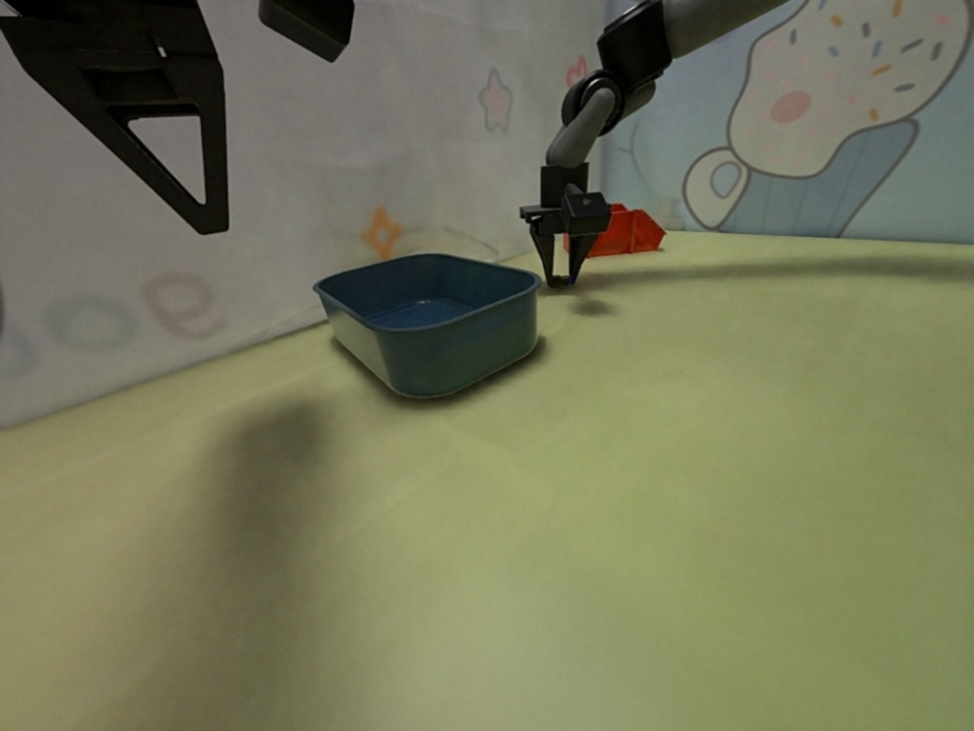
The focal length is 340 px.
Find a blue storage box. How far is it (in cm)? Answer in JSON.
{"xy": [478, 315], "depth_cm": 26.1}
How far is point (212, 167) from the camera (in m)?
0.18
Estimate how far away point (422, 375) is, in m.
0.26
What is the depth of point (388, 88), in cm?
40.7
